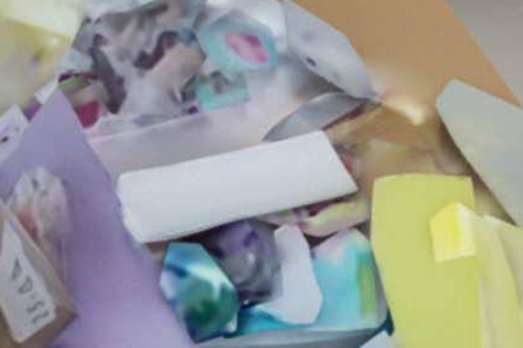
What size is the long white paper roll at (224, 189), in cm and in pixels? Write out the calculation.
Real size ≈ 15.5 cm
Edge pixels: (125, 211), (343, 163)
Size in the image = sqrt((343 - 125)^2 + (211 - 163)^2) = 223 px
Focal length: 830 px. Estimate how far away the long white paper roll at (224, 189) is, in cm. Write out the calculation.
Distance = focal length * real size / size in the image = 830 * 15.5 / 223 = 57.7 cm
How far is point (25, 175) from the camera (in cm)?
53.6
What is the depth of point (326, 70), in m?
0.688
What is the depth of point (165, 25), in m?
0.782
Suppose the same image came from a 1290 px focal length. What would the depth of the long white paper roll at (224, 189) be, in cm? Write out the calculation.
Distance = focal length * real size / size in the image = 1290 * 15.5 / 223 = 89.7 cm
